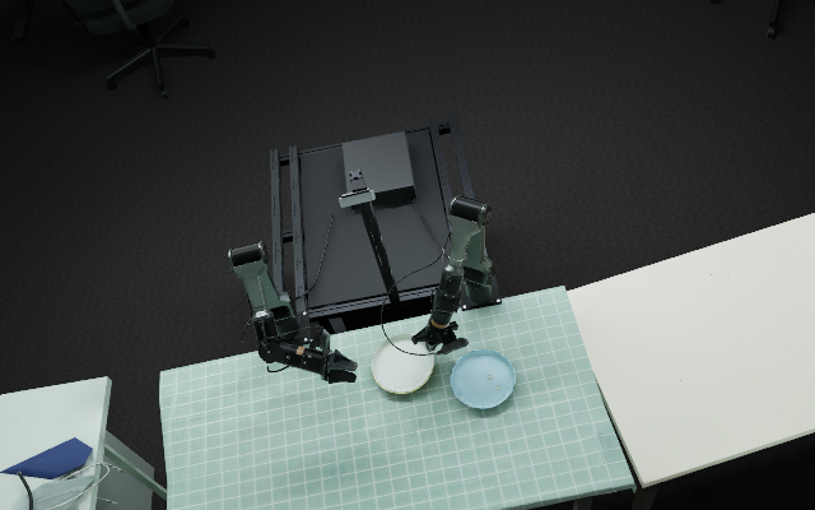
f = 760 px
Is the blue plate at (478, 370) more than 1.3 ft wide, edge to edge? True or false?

false

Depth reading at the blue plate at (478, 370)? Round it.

7 ft

